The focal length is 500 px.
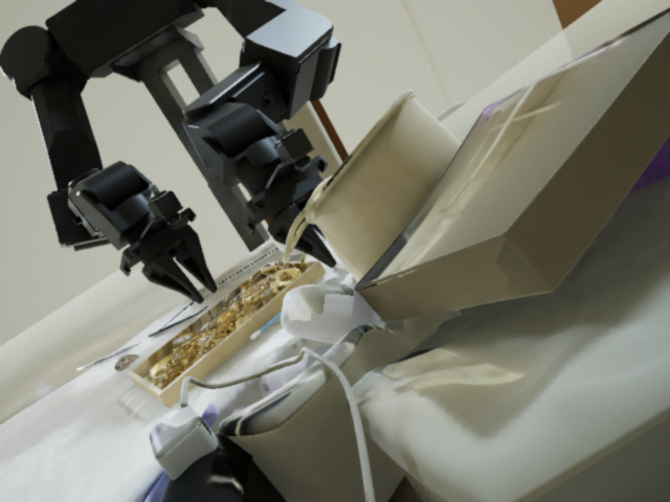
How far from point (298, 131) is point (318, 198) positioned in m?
0.10

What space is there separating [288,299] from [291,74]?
42.1 centimetres

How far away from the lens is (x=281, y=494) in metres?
0.30

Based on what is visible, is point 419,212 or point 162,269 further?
point 162,269

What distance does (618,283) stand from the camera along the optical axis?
246 millimetres

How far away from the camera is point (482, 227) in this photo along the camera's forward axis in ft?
0.78

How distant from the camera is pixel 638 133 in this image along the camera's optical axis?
0.777ft

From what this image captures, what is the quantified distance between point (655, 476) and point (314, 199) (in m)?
0.28

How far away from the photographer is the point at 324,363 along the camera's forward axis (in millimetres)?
266

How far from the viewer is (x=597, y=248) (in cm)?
29.7

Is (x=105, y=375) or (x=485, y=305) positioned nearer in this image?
(x=485, y=305)

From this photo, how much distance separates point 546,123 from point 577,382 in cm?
15.6

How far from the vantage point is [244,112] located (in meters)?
0.55

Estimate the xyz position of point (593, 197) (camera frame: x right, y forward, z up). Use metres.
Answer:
(0.116, 0.225, 0.024)

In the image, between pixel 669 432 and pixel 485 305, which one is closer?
pixel 669 432

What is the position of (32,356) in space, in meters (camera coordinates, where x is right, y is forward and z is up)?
(-0.721, 1.198, -0.251)

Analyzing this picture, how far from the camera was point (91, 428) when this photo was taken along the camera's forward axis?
52.3cm
